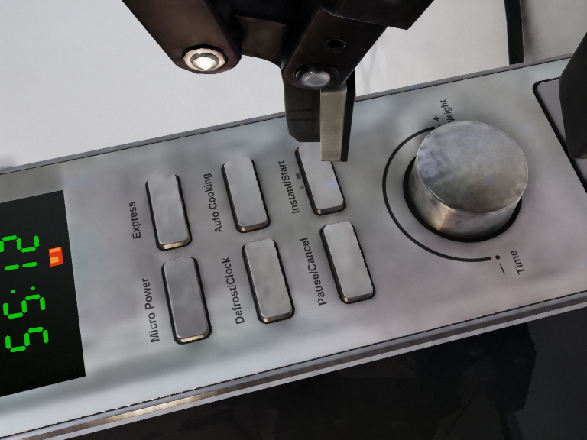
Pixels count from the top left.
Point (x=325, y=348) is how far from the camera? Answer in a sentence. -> The camera is 176 millimeters from point (x=325, y=348).
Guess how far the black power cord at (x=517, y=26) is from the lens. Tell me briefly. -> About 310 millimeters from the camera.
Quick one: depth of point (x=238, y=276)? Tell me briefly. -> About 185 millimeters.
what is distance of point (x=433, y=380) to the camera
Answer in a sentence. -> It's about 171 millimeters away.
